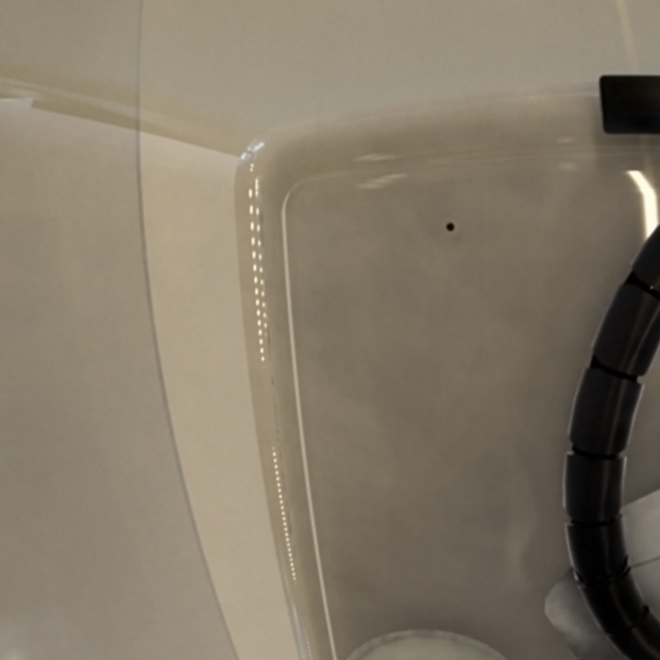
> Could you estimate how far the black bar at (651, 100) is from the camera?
0.055 meters
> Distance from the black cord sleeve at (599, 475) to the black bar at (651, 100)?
0.058 meters
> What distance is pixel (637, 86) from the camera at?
0.056 meters
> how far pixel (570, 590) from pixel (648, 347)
0.052 meters
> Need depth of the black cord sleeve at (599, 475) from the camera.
0.067 meters
